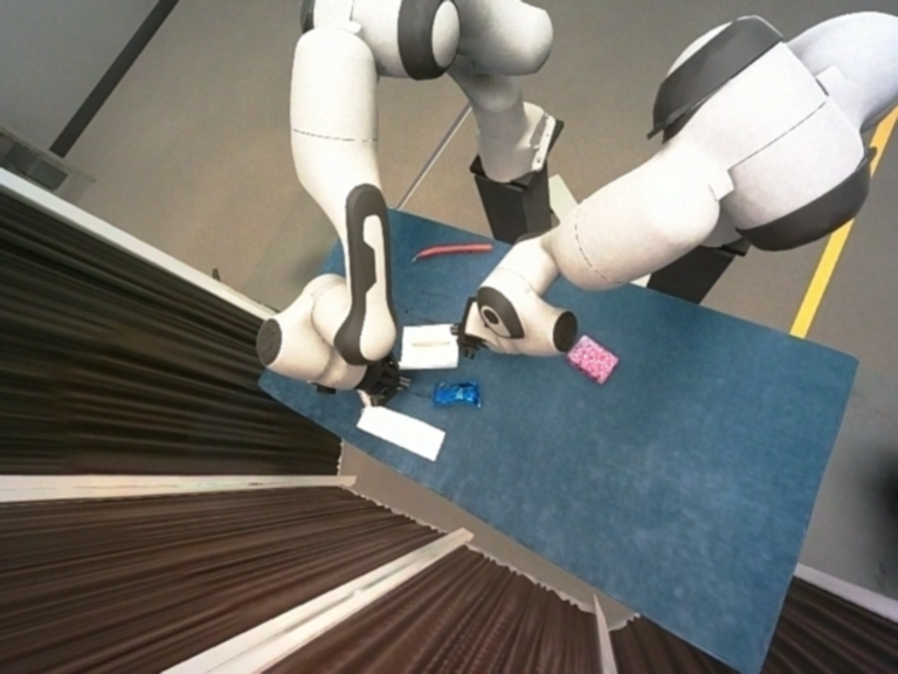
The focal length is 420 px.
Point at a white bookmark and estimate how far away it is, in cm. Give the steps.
Location: (392, 427)
Edges: (361, 409), (439, 448)
Apparent size = sqrt((439 - 361)^2 + (448 - 409)^2) = 87 px
Physical size ≈ 21.1 cm
Depth = focal length * physical size / apparent size = 420 * 21.1 / 87 = 101.9 cm
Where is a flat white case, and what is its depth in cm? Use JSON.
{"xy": [409, 359], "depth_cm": 101.7}
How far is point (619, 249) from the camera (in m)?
0.431
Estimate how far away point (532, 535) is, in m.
0.837
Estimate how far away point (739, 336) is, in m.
0.844
